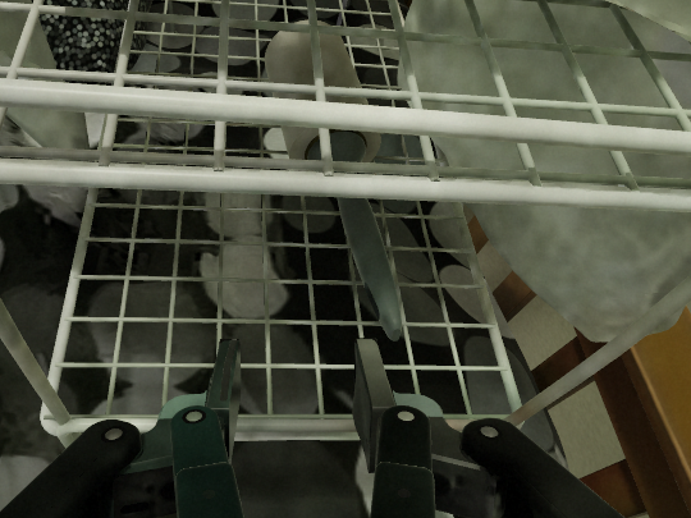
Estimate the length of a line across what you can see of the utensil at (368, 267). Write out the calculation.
True size ≈ 1.7 cm
Edges: (358, 271), (388, 261)
Apparent size = √((388 - 358)² + (271 - 261)²) = 32 px
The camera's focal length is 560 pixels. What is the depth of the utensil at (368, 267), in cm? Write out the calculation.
Depth = focal length × true size / apparent size = 560 × 1.7 / 32 = 29.8 cm
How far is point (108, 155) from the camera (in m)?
0.132
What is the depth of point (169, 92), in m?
0.117
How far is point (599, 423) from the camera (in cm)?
138.9
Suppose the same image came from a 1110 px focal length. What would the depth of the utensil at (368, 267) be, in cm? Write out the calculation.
Depth = focal length × true size / apparent size = 1110 × 1.7 / 32 = 59.0 cm
